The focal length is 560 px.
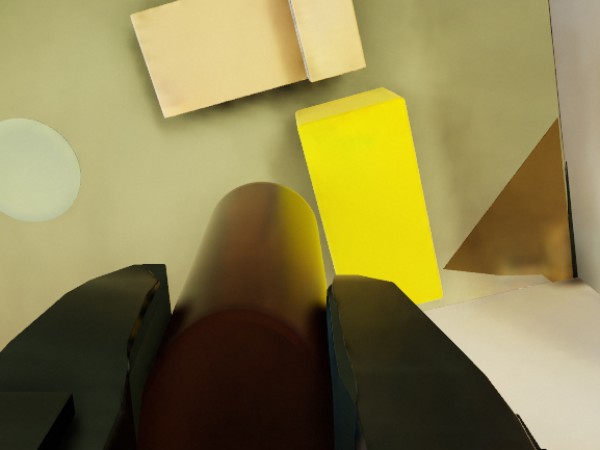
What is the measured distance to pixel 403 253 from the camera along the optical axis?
15.8 cm

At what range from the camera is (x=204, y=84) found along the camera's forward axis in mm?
156

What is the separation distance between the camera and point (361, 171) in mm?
150

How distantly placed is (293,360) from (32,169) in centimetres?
14.2

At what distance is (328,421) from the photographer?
0.215ft

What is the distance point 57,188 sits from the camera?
0.589 feet

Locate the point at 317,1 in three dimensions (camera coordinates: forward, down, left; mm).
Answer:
(137, -55, -4)

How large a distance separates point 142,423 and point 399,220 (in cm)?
10.3

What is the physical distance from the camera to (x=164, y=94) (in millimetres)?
157

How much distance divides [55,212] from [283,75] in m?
0.09

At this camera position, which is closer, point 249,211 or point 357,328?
point 357,328

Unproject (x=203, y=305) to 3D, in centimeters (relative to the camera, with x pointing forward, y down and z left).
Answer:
(7.6, 1.1, 1.3)

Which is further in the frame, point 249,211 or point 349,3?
point 349,3

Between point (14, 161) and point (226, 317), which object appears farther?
point (14, 161)

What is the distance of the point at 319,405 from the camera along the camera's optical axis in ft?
0.22

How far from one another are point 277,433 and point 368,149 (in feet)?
0.32

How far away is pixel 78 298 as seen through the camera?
75mm
